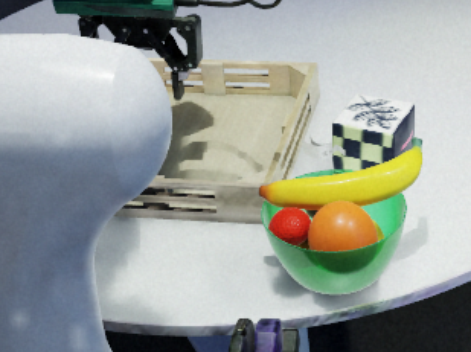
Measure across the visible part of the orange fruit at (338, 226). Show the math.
True size ≈ 6.6 cm
Edge pixels: (309, 226), (374, 226)
Size in the image = 374 - 309 = 65 px
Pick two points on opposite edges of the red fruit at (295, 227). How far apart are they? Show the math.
True size ≈ 4.1 cm
Edge pixels: (274, 213), (307, 235)
Size in the image = sqrt((307 - 274)^2 + (235 - 213)^2) = 40 px
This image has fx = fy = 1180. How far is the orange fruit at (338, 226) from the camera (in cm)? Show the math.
Depth = focal length * true size / size in the image = 1180 * 6.6 / 65 = 119.8 cm
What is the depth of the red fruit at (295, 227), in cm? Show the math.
Depth = focal length * true size / size in the image = 1180 * 4.1 / 40 = 121.0 cm
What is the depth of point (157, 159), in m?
0.715
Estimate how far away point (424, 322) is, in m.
2.325
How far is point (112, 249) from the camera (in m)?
1.334
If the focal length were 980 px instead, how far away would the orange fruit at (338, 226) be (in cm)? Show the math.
Depth = focal length * true size / size in the image = 980 * 6.6 / 65 = 99.5 cm
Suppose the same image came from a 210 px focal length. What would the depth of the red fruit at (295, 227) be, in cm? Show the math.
Depth = focal length * true size / size in the image = 210 * 4.1 / 40 = 21.5 cm
